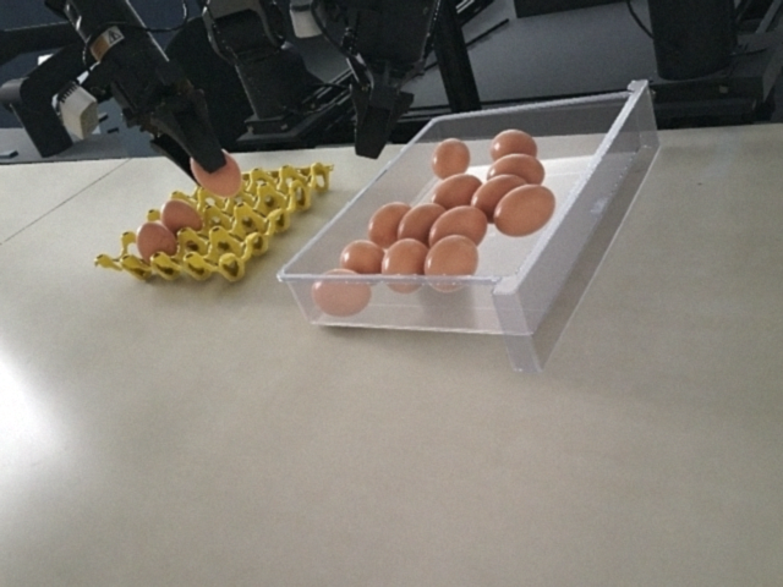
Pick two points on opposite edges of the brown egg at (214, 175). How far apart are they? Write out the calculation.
True span ≈ 4.2 cm
Edge pixels: (198, 180), (239, 169)
Span in the image = √((239 − 198)² + (180 − 169)²) = 42 px
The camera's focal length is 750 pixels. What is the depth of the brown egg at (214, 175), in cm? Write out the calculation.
Depth = focal length × true span / span in the image = 750 × 4.2 / 42 = 75.0 cm
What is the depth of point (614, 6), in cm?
121.1
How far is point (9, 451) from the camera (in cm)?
65.6
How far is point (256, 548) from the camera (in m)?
0.474
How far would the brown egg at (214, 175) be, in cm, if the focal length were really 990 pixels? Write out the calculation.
Depth = focal length × true span / span in the image = 990 × 4.2 / 42 = 99.0 cm
